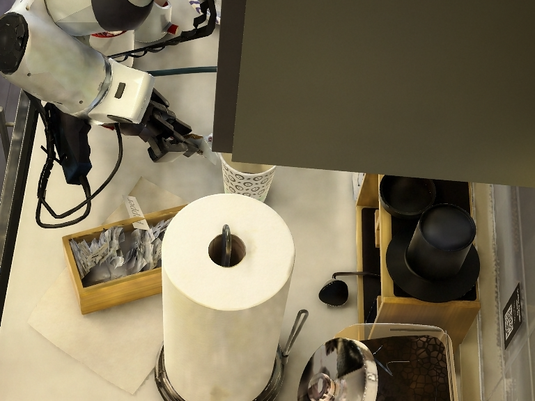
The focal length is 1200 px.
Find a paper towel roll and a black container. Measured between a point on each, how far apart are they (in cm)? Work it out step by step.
Paper towel roll: pixel (230, 345), depth ≈ 132.3 cm
Black container: pixel (447, 260), depth ≈ 137.3 cm
Offset across the image ≈ 26.4 cm
Depth offset = 137.3 - 132.3 = 5.0 cm
Straight-line distance = √(offset across the image² + depth offset²) = √(26.4² + 5.0²) = 26.9 cm
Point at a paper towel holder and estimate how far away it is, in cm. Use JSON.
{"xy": [281, 356], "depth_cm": 154.2}
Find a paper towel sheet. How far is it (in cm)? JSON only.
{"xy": [136, 345], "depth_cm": 156.6}
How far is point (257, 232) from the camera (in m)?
1.30
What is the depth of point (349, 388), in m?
1.37
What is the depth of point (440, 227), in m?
1.38
